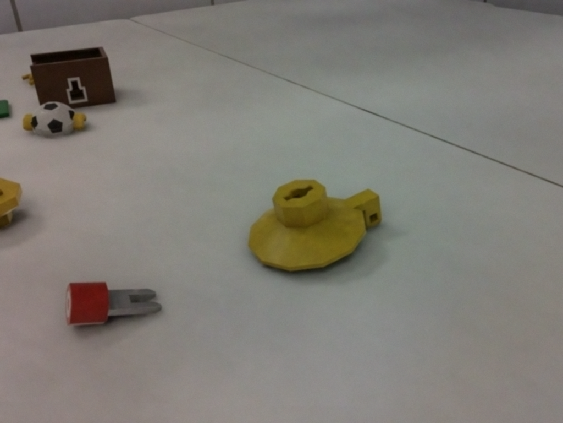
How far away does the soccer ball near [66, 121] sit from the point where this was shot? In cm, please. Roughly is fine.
51

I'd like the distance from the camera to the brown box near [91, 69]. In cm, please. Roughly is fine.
57

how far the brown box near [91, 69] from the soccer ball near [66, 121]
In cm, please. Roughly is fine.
9

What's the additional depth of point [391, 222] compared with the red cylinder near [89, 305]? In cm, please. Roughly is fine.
9

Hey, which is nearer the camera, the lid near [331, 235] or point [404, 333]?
point [404, 333]

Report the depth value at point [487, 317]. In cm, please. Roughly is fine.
27

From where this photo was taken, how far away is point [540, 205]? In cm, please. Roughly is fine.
37

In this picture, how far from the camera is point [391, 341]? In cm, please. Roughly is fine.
26

